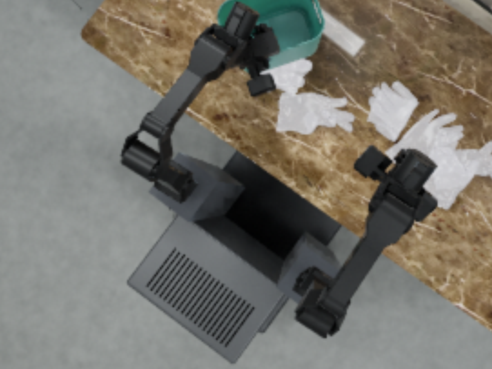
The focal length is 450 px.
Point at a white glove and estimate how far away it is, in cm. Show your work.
Location: (307, 108)
Edge pixels: (280, 113), (352, 113)
Apparent size = 352 - 280 = 72 px
Real size ~ 20.4 cm
Distance = focal length * real size / apparent size = 450 * 20.4 / 72 = 127.5 cm
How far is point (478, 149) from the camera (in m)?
1.297
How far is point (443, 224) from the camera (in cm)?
127.8
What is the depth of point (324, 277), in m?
1.093
